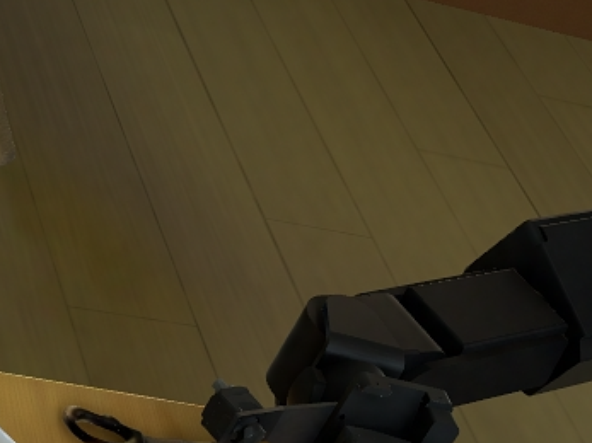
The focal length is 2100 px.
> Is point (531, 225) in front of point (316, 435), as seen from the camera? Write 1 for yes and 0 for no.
0
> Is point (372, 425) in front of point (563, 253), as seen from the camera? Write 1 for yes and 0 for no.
1
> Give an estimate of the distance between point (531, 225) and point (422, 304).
11 centimetres
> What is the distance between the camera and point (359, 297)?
134 centimetres
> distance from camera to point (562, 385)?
146 centimetres
